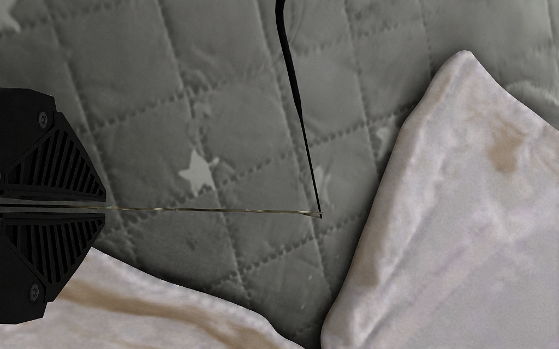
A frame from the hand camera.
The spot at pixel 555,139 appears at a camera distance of 404 millimetres.
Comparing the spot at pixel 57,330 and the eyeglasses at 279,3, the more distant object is the spot at pixel 57,330.
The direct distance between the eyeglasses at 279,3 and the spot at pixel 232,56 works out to 80 millimetres.
